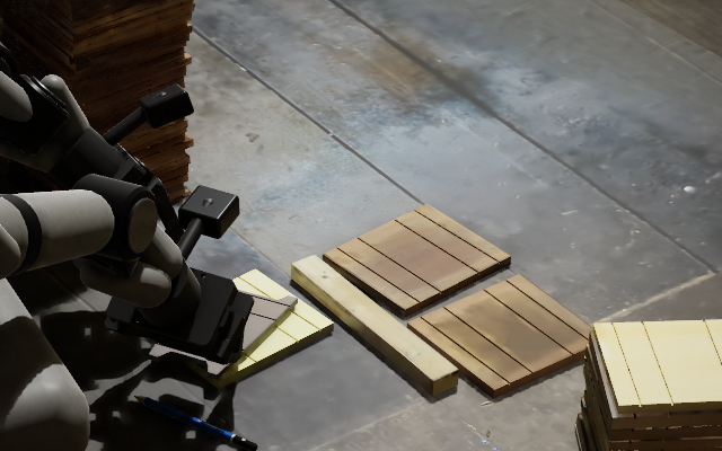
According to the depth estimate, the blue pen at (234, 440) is 248 cm from the camera.
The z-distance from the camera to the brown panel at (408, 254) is 272 cm.
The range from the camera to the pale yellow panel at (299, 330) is 262 cm.
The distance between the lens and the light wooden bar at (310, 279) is 267 cm.
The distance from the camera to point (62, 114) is 251 cm.
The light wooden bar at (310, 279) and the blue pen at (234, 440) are 24 cm apart.
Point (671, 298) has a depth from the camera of 269 cm.
